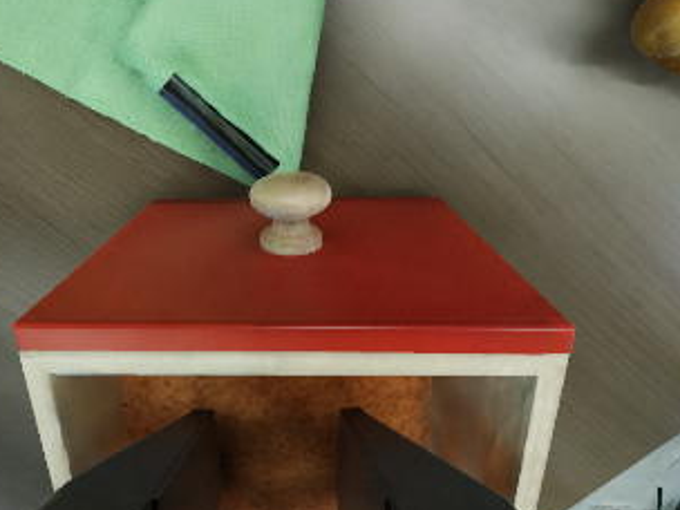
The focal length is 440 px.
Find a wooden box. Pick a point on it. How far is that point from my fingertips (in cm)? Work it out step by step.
Where the fingertips would meet: at (280, 402), depth ~ 14.6 cm
Wooden box: at (435, 291), depth ~ 9.8 cm
Ahead = object depth - fingertip depth = 9.8 - 14.6 = -4.8 cm
Right of the fingertips ~ 3.6 cm
Down from the fingertips ~ -4.5 cm
Distance = sqrt(ahead**2 + right**2 + down**2) = sqrt((-4.8)**2 + 3.6**2 + (-4.5)**2) = 7.5 cm
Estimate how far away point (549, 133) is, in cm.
16.5
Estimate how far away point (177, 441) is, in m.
0.099
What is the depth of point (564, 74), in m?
0.158
